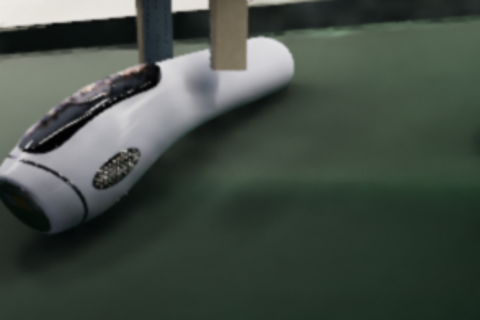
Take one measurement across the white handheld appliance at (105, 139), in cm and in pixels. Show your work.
Physical size ~ 17.9 cm
Opposite edges: (7, 208), (255, 37)
Size in the image = sqrt((255 - 7)**2 + (208 - 37)**2) = 301 px
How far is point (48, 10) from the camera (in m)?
1.126
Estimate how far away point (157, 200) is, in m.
0.810
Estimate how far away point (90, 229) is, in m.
0.804
